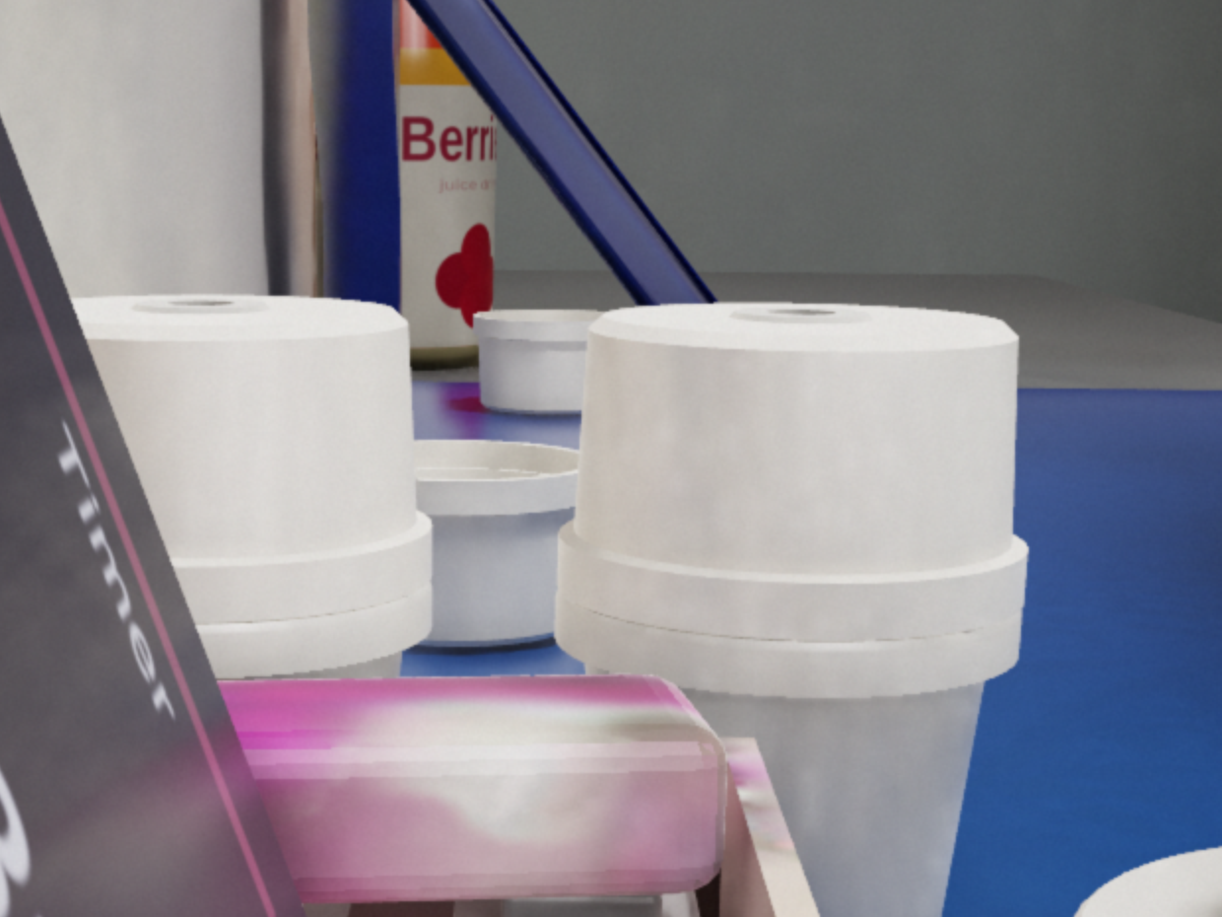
Please work out how wide the white cup seen at x=718, y=436 is. (in centimeters) Number only. 4.5
